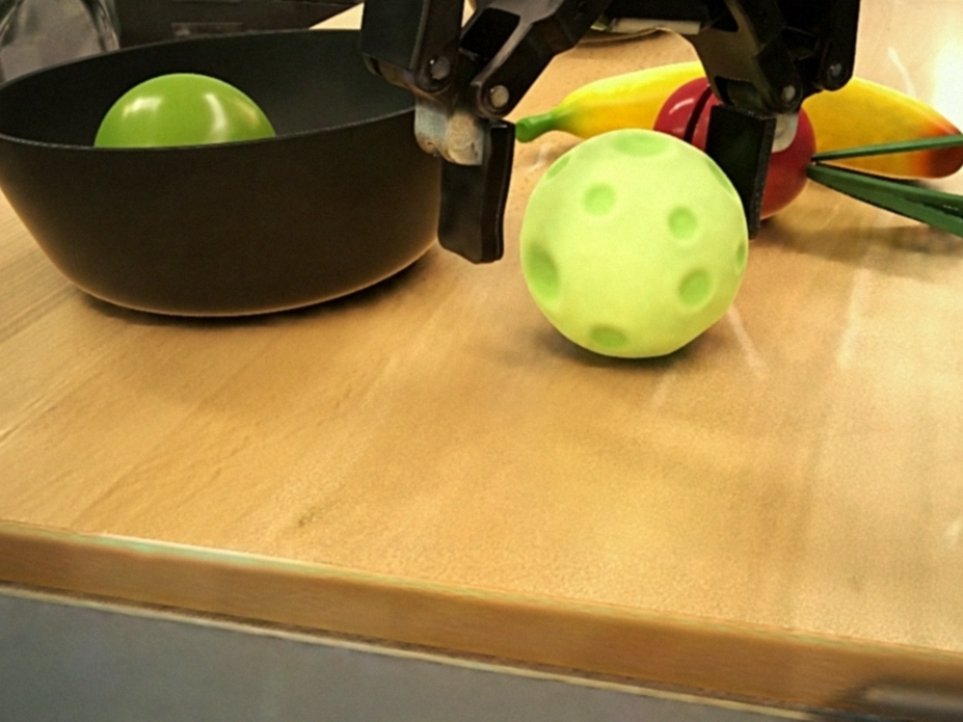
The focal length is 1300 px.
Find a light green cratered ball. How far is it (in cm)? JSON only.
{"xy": [642, 229], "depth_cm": 34.2}
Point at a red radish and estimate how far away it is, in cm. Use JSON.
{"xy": [933, 211], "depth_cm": 42.6}
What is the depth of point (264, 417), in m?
0.356
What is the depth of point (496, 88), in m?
0.316
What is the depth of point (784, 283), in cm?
42.4
